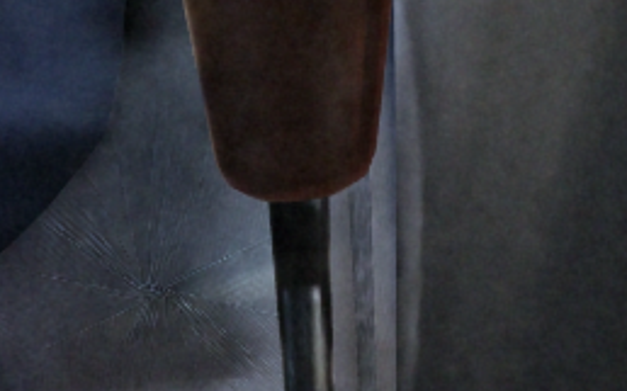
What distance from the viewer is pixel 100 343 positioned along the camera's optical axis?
0.372 feet

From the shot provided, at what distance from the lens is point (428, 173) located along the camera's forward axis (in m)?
0.12

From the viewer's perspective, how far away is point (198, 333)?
0.12m

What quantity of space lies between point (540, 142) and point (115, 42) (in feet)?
0.37

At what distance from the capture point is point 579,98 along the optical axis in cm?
11.7

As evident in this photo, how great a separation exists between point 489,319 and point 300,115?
0.13 meters

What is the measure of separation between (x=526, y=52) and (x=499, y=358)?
102 mm

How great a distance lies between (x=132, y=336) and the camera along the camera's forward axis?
11.6cm

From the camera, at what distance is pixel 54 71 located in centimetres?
8.0

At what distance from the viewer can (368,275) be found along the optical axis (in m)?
0.12

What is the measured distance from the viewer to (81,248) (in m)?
0.10

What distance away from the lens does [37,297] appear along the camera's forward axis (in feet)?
0.34

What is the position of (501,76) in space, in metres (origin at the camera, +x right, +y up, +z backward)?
(0.050, 0.030, -0.116)

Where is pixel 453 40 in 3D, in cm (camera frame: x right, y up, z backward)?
(3.5, 3.8, -11.1)

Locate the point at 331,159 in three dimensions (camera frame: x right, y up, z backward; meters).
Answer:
(0.002, 0.003, -0.039)

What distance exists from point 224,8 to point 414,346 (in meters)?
0.13
